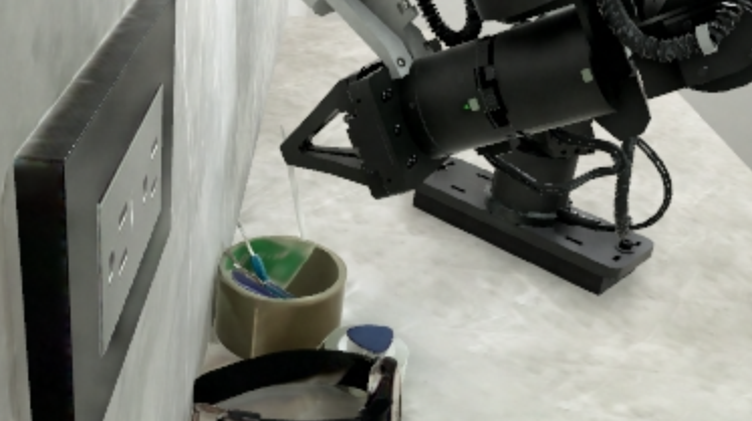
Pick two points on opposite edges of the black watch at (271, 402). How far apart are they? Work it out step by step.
True size ≈ 12.0 cm
Opposite edges: (193, 401), (401, 404)
Size in the image = sqrt((401 - 193)^2 + (404 - 401)^2) = 208 px
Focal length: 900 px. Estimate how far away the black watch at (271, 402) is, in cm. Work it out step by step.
Distance from the camera = focal length * true size / size in the image = 900 * 12.0 / 208 = 51.9 cm
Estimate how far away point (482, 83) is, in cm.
46.9
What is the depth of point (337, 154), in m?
0.55
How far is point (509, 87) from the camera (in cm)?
45.2
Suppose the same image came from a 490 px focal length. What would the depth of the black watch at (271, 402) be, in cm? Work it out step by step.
Distance from the camera = focal length * true size / size in the image = 490 * 12.0 / 208 = 28.3 cm
